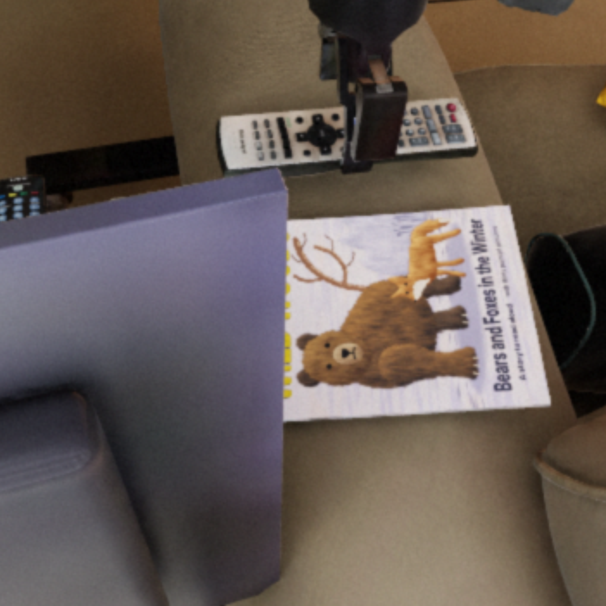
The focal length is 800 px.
Has the point at (449, 7) got more than 300 centimetres of space between it and the camera? True or false?
false
Please report the distance between the lens and the point at (337, 423).
49.4 centimetres
What's the distance from my viewpoint to the point at (258, 180)?
19.8 centimetres
what depth is the point at (320, 356) at
51.1 centimetres
Which one is closer to the lens, the point at (287, 385) or the point at (565, 304), in this image?
the point at (287, 385)
The point at (163, 168) is how far from the camera?
134.8 centimetres
What's the straight distance from the point at (320, 356) over to the point at (565, 304)?
30.7 centimetres
